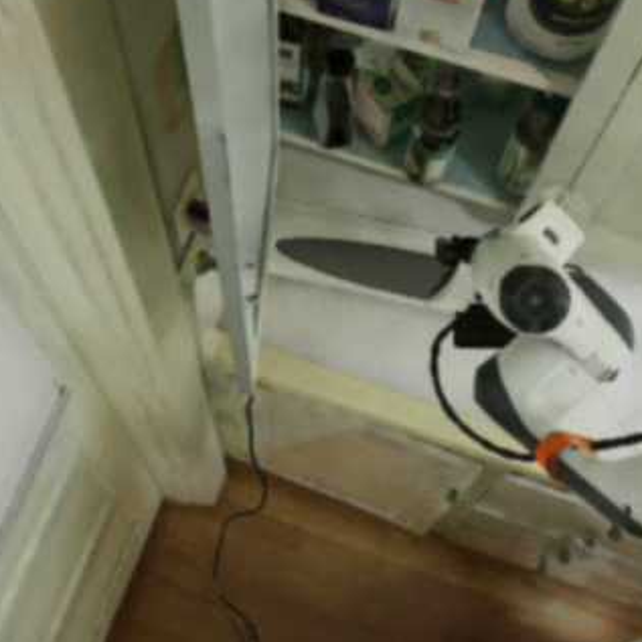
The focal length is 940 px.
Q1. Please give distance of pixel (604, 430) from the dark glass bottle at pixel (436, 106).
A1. Around 0.72 metres.

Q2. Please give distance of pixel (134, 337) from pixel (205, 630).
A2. Around 1.31 metres.

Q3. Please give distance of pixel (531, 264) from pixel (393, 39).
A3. Around 0.39 metres.

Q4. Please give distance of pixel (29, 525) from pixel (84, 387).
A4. Around 0.23 metres.

